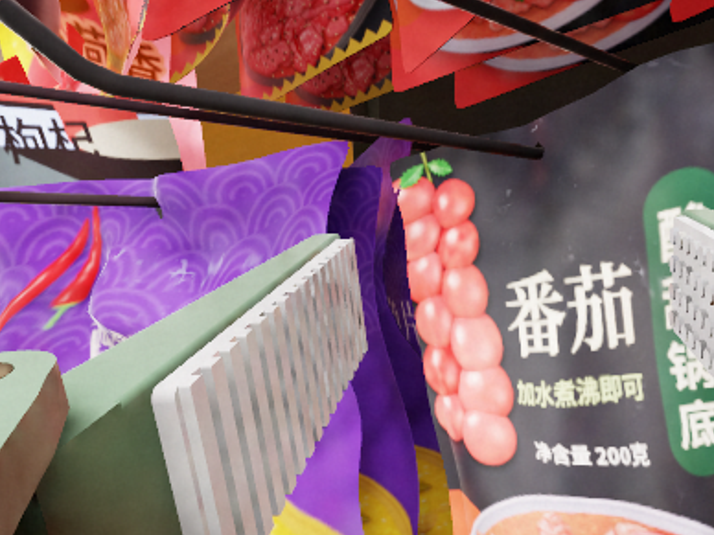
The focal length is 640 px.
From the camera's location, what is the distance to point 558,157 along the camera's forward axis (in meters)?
0.22

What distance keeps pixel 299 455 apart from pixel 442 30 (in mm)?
224

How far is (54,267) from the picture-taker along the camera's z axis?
33.9 centimetres

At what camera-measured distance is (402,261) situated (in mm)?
325

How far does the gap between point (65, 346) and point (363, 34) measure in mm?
211

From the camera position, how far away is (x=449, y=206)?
0.870ft

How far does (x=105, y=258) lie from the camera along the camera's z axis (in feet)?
1.11

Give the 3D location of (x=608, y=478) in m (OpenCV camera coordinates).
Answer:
(0.085, 0.072, 0.200)

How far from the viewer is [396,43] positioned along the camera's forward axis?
0.33m

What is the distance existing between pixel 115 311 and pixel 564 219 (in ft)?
0.66

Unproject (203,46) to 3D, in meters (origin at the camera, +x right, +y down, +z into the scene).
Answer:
(-0.078, -0.119, 0.377)

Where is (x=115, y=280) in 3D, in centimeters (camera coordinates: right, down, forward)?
(-10.4, 0.7, 31.4)

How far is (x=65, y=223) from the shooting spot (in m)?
0.34

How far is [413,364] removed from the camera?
0.29m

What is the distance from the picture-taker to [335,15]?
35.7 centimetres

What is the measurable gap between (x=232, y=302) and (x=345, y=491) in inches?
8.38
